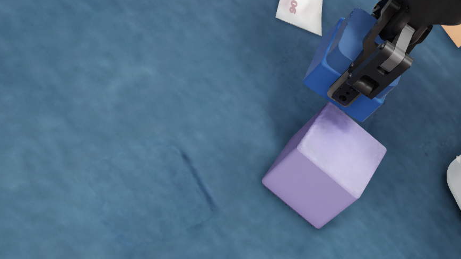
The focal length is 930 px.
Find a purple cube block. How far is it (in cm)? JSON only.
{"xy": [322, 170], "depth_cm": 80.0}
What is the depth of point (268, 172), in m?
0.847
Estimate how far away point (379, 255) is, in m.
0.876
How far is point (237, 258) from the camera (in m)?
0.800
